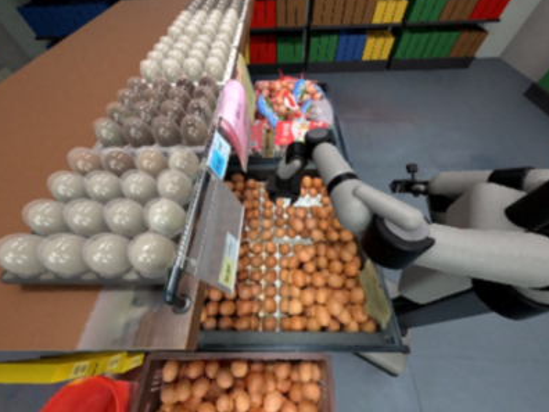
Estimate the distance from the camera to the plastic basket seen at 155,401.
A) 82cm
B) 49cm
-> B) 49cm
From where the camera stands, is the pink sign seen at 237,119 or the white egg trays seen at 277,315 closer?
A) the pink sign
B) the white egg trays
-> A) the pink sign
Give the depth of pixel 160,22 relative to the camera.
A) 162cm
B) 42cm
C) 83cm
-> C) 83cm
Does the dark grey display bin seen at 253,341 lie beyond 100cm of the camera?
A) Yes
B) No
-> B) No
